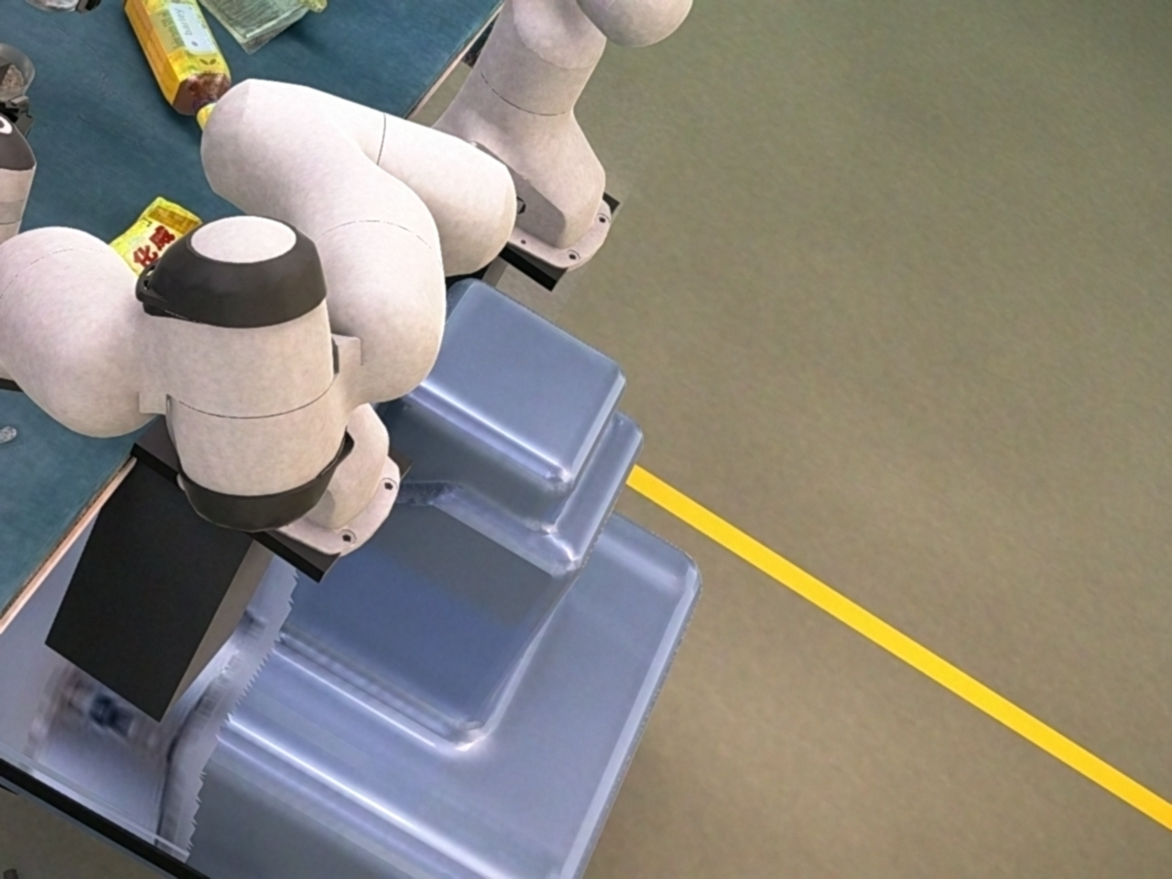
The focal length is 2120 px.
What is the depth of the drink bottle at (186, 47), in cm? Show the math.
True span ≈ 7.1 cm
Endpoints: (150, 65), (213, 35)
Apparent span = √((213 - 150)² + (65 - 35)²) = 70 px
Distance from the camera = focal length × true span / apparent span = 2120 × 7.1 / 70 = 215.0 cm
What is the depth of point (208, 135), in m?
1.638
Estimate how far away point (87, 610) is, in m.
2.052
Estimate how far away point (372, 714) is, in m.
2.237
